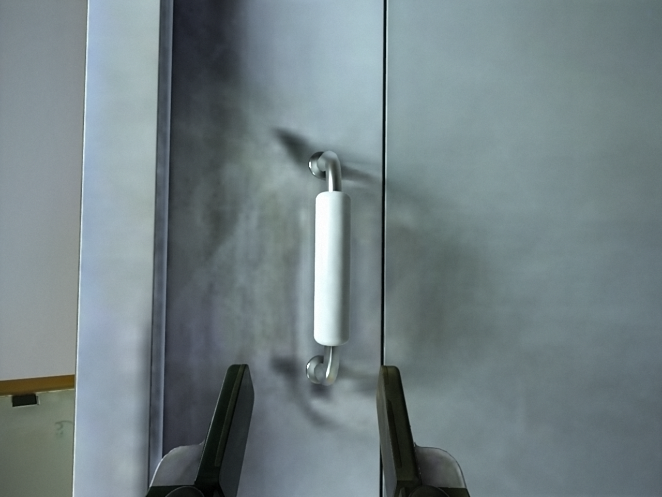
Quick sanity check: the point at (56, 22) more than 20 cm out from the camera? Yes
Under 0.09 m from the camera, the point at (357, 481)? No
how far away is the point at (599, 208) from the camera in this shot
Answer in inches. Somewhere near 11 in.
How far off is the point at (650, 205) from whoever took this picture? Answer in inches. Depth: 12 in.
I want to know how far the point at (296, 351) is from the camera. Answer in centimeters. Maybe 19 cm.
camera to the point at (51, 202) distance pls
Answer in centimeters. 27 cm or so.
